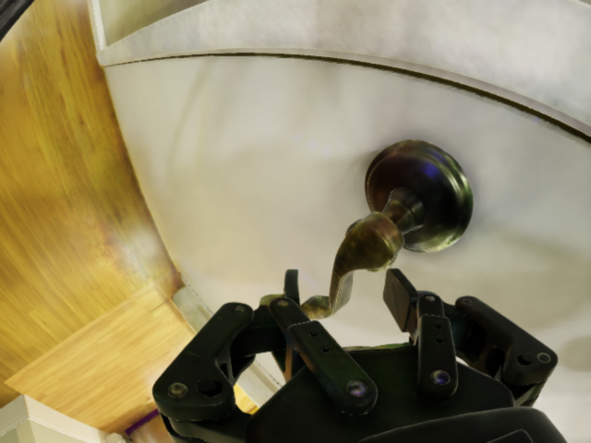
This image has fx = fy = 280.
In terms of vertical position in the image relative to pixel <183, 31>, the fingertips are further down.
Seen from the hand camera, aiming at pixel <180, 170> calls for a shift up.
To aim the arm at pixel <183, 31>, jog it 133mm left and 195mm up.
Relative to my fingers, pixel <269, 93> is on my left.
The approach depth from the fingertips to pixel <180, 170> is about 301mm.
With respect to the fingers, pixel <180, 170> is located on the left.
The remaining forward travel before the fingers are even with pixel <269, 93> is 61mm.
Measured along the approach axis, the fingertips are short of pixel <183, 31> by 93mm.
